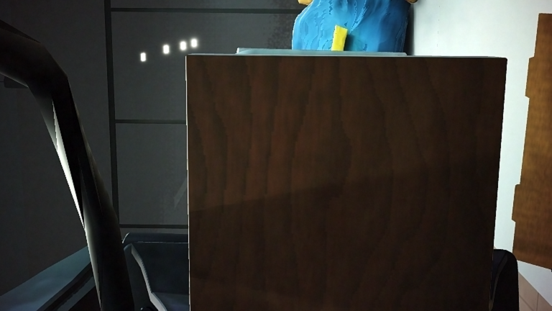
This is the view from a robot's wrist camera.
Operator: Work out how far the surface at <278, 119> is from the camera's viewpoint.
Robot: The depth is 0.124 metres.
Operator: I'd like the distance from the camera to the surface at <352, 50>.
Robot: The camera is 1.055 metres from the surface at <352, 50>.
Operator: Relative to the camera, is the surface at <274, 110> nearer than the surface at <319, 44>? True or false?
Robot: True
